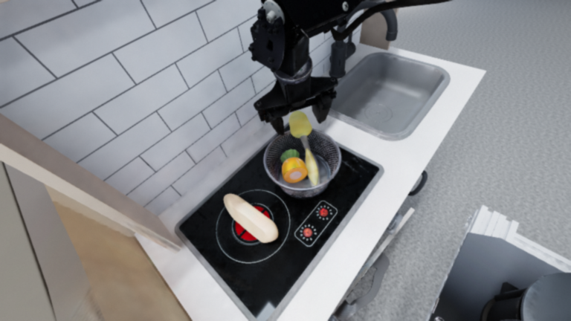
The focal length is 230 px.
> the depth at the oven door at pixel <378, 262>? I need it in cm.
41.5 centimeters.
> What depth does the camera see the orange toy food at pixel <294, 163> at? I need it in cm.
33.2 centimeters.
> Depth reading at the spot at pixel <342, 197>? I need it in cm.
33.3 centimeters.
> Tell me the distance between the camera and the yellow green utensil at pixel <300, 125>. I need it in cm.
33.5 centimeters.
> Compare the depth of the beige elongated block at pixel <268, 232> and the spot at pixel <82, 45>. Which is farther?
The beige elongated block at pixel <268, 232>.
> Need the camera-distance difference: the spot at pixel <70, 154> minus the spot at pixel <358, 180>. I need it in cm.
-11.4 centimeters.
